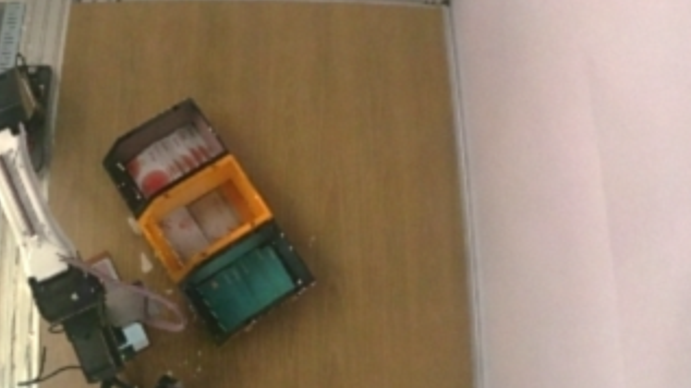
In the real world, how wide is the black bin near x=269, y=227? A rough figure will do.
roughly 12 centimetres

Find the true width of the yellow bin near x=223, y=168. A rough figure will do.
roughly 12 centimetres

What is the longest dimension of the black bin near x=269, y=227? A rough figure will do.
roughly 18 centimetres

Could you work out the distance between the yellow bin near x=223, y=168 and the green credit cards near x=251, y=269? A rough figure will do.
roughly 17 centimetres

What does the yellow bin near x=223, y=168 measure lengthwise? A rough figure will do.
roughly 18 centimetres

